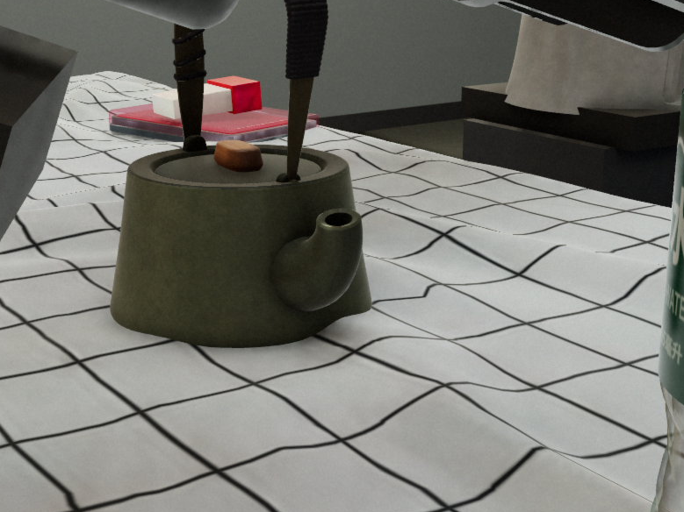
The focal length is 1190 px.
is the dark green kettle at (308,276) further away than 20 centimetres from cam
Write 1 for yes and 0 for no.
1
If I drew a straight line from the dark green kettle at (308,276) to the point at (168,481), how long would it be (centimetres)? Just the number.
10.3
If you measured from the camera, how much farther would the point at (77,272) be than the point at (430,485) (centimetres)? Just the number.
17.4
Compute the depth of the point at (292,251) in camera coordinates. (Unit: centimetres) Just the number.
39.5
